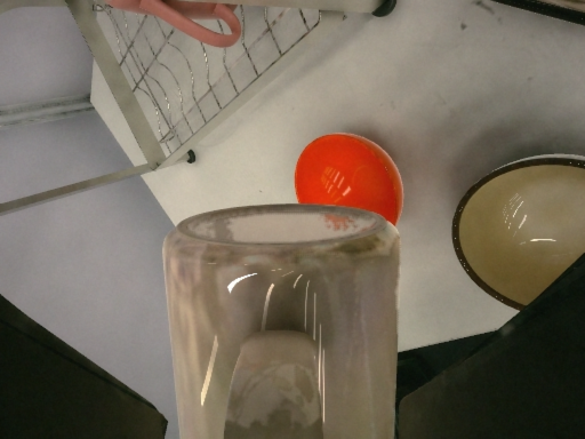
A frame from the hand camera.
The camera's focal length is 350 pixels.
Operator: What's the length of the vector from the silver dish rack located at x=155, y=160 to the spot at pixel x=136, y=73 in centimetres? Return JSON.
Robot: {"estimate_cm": 18.1}
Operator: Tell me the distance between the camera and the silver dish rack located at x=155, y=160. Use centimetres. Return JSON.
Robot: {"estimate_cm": 52.1}
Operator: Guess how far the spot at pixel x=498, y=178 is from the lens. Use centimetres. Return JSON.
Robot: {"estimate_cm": 24.7}
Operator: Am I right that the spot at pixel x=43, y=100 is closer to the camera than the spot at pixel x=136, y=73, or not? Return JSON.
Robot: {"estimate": false}
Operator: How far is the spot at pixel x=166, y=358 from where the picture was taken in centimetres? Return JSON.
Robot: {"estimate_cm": 67.0}
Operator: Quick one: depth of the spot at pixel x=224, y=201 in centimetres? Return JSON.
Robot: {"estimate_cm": 56.4}
